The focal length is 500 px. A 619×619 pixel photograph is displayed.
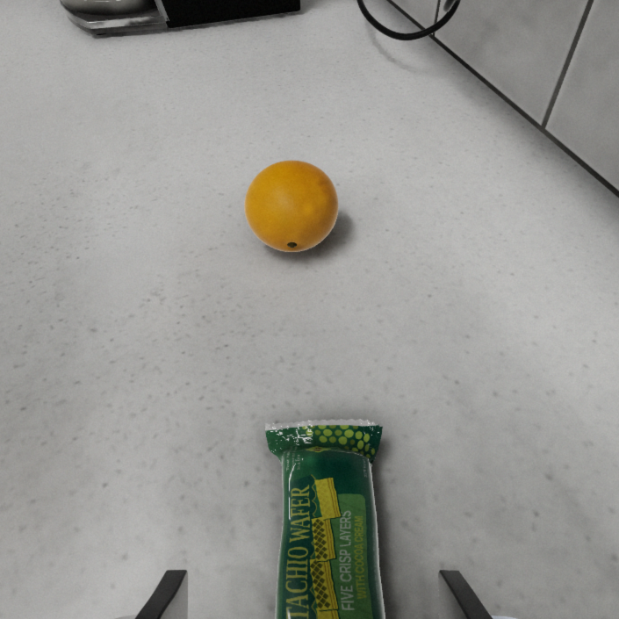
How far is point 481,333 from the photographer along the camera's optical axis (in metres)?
0.292

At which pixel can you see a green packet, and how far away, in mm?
[321,605], 182 mm

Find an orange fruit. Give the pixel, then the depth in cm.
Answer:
(298, 197), 29.9 cm

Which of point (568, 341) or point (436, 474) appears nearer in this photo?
point (436, 474)

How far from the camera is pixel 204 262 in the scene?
333 mm

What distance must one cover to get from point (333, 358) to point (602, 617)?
16.2cm

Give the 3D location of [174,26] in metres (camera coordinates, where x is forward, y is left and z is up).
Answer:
(0.575, 0.155, 0.325)

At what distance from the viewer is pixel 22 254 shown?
0.340 metres

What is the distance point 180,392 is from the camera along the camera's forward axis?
0.269 meters

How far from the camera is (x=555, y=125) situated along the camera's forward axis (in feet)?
1.353

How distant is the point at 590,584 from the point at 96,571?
0.207 meters

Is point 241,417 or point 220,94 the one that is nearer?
point 241,417

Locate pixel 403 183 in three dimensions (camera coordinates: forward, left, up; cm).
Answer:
(38.6, -7.2, 9.6)

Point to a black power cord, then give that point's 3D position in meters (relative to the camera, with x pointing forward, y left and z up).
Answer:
[453, 0], at (0.375, -0.107, 0.230)

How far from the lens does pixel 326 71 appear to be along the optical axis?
50.9 cm

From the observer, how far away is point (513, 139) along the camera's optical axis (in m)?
0.424

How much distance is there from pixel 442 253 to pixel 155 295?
0.622 feet

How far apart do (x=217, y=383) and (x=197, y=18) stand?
48.9 centimetres

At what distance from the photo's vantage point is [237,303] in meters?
0.309

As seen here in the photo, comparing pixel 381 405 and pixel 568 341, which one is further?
pixel 568 341
